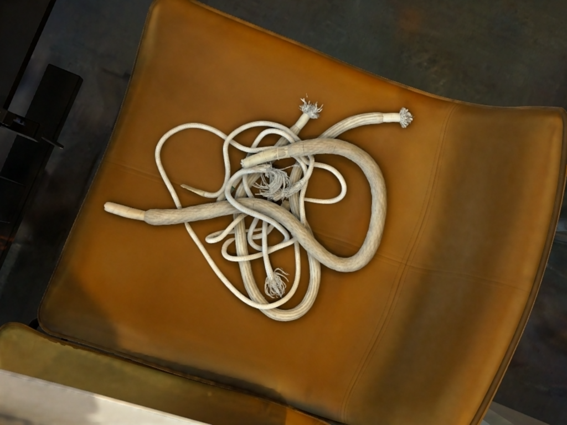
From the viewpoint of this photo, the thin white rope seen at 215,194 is 40.9 inches away.
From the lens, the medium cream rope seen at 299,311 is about 40.1 inches away.
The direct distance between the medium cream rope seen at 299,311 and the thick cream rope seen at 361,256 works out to 4.1 inches.
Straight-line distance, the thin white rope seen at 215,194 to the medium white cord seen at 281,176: 3.5 inches.
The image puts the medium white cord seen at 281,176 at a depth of 40.0 inches.
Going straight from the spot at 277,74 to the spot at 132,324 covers 14.1 inches.
